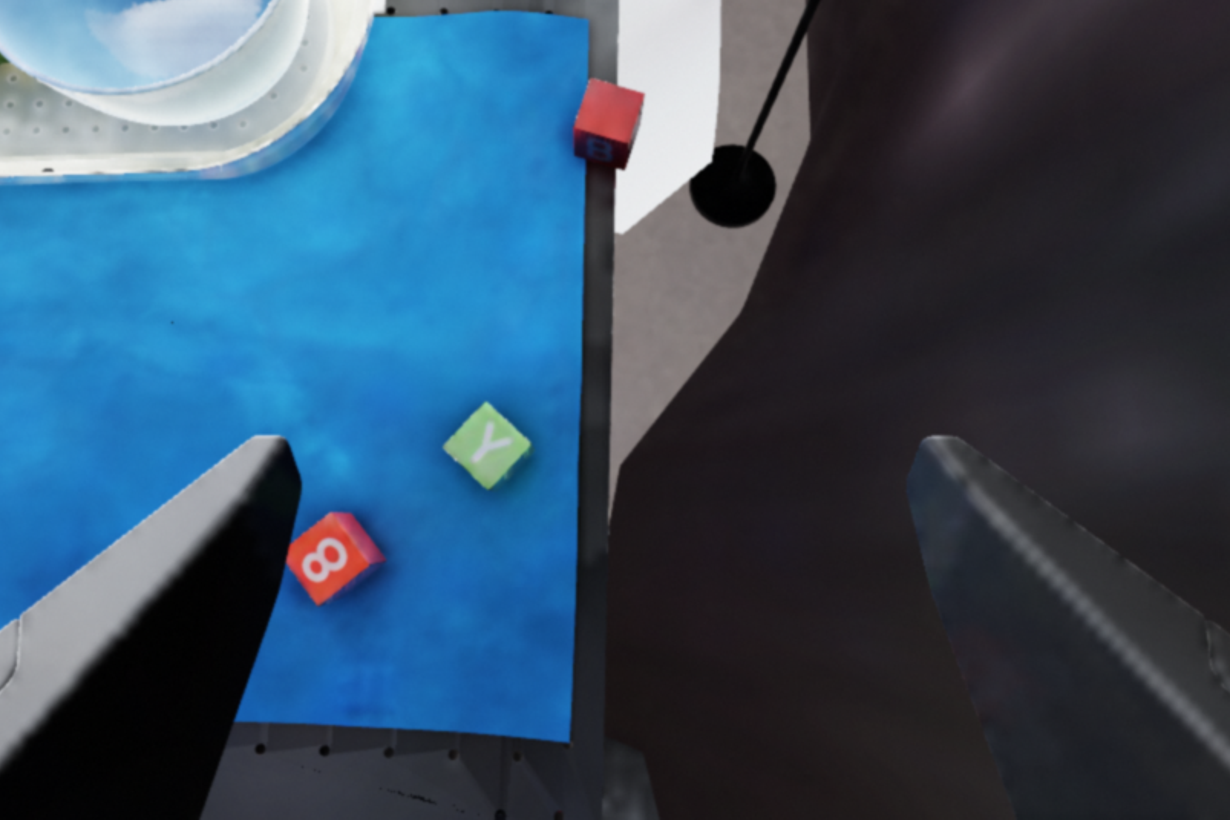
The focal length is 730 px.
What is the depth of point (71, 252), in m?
0.383
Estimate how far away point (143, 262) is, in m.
0.382
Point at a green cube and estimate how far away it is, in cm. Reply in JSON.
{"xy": [487, 455], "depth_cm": 33.4}
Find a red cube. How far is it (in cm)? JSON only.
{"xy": [599, 138], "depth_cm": 36.8}
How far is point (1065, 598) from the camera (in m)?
0.072
